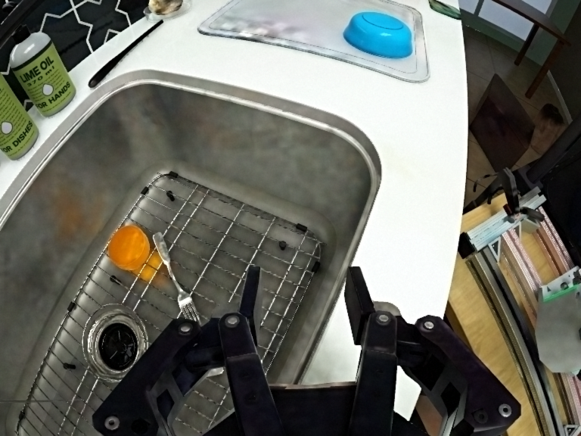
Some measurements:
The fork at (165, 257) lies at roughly 0.44 meters from the camera.
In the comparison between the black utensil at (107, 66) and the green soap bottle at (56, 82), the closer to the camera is the green soap bottle.
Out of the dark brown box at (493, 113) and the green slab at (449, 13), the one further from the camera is the dark brown box.
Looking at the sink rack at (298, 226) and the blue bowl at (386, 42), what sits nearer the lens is the blue bowl.
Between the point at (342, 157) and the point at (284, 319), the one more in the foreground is the point at (342, 157).
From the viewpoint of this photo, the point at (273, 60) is 0.36 meters away.
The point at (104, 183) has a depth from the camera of 0.43 meters.
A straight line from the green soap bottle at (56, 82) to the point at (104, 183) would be 0.20 meters long.
